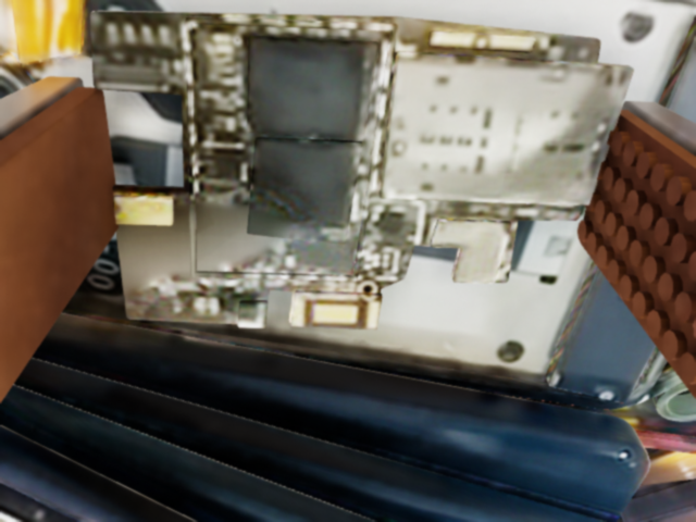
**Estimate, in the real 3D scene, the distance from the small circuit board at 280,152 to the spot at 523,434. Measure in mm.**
67 mm

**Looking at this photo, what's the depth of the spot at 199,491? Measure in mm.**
93 mm

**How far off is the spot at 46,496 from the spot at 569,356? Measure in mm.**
88 mm

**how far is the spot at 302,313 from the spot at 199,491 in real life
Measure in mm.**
30 mm

